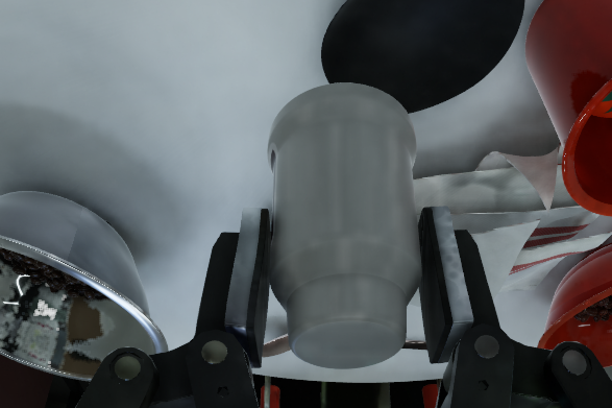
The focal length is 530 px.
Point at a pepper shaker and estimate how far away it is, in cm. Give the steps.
Pixel: (337, 197)
Edge pixels: (271, 227), (417, 224)
Span in pixels = sqrt((417 - 271)^2 + (227 - 224)^2) = 146 px
True span ≈ 3.6 cm
Depth = focal length * true span / span in pixels = 530 * 3.6 / 146 = 13.1 cm
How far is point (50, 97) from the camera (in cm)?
28.0
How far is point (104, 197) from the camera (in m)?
0.336
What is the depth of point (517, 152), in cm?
29.8
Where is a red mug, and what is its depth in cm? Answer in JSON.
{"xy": [604, 44], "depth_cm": 18.3}
